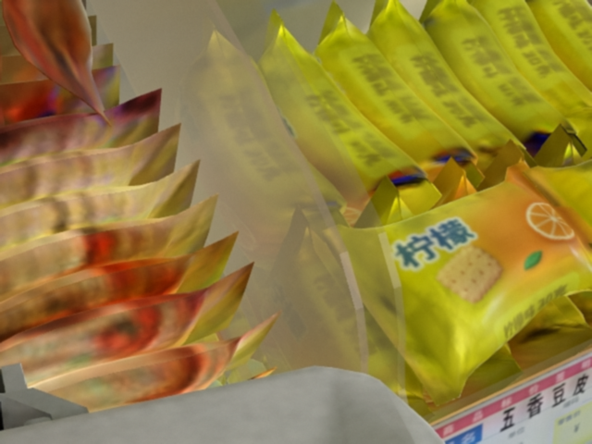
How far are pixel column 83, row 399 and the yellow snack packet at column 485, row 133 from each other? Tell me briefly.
About 21.3 cm, straight-line.
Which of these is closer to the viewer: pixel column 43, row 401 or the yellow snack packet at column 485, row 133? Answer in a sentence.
Pixel column 43, row 401 sits closer.
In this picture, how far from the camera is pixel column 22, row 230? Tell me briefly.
27.1 cm or so.
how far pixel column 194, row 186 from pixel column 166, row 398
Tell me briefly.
15.0 cm
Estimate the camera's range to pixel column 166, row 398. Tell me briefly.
Depth: 17.3 cm.
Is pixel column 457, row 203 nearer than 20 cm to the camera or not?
No.
